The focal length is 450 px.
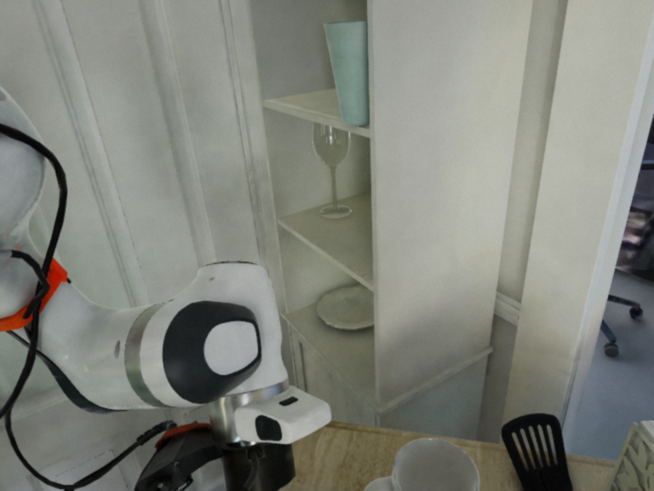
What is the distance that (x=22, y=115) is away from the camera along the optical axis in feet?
0.94

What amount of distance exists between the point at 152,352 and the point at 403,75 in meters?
0.45

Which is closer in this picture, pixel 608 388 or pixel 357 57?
pixel 357 57

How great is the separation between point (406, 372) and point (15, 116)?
718 millimetres

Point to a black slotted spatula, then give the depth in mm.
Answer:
[543, 482], 592 mm

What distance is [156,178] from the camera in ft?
3.29

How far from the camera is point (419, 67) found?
1.956ft

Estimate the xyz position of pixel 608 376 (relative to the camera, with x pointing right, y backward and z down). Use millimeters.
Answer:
(1214, -1958, 564)

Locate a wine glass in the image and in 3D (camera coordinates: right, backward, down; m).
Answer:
(325, 144), at (-0.003, -0.887, -0.197)

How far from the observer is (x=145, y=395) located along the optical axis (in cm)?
38.2

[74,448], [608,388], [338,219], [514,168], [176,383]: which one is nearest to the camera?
[176,383]

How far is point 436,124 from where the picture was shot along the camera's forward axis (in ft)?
2.13

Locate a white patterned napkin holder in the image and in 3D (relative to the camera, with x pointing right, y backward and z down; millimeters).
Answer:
(649, 478), at (332, -467, 240)

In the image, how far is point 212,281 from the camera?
44.2cm

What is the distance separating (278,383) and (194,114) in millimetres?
722

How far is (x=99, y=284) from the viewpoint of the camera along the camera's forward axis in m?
1.01

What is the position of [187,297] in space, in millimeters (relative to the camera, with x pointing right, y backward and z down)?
(-126, -412, 47)

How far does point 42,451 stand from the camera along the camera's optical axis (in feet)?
3.53

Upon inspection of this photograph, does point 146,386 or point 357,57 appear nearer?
point 146,386

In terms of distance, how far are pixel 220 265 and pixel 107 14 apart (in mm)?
666
